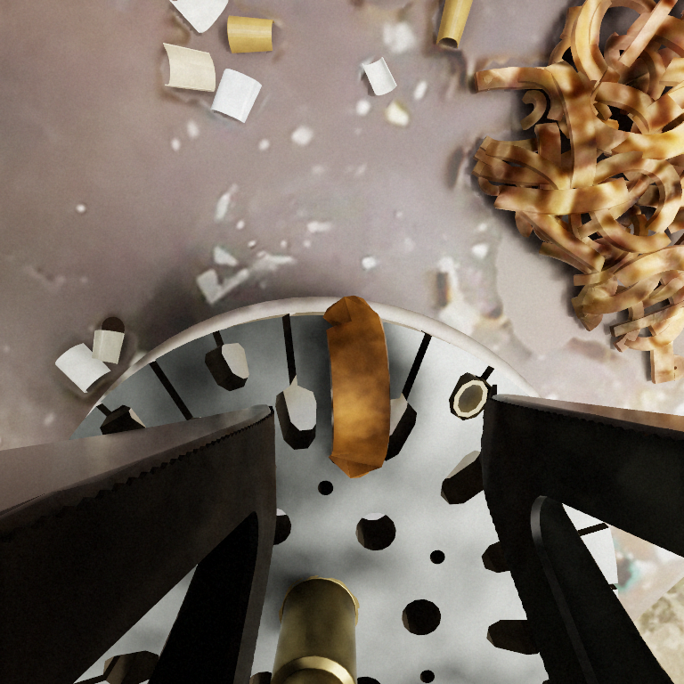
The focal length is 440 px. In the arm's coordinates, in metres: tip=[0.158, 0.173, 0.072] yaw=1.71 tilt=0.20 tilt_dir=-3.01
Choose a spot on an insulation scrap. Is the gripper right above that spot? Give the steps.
Insulation scrap: at (236, 94)
Going straight down, the gripper lands at: (377, 424)
Error right in the picture ≈ -0.047 m
Error up in the picture ≈ 0.099 m
Picture right, in the arm's axes = (cos(yaw), sin(yaw)) = (cos(1.71), sin(1.71)) = (-0.139, 0.990)
Picture up, in the arm's axes = (-sin(yaw), cos(yaw)) = (-0.990, -0.139)
Move = error right * picture right + error up * picture up = -0.047 * (-0.139, 0.990) + 0.099 * (-0.990, -0.139) = (-0.091, -0.060) m
Target = tip + move = (0.158, 0.173) + (-0.091, -0.060) = (0.067, 0.113) m
Distance to move = sqrt((-0.091)^2 + (-0.060)^2) = 0.109 m
Lined up (within 0.02 m)? 0.109 >= 0.02, so no
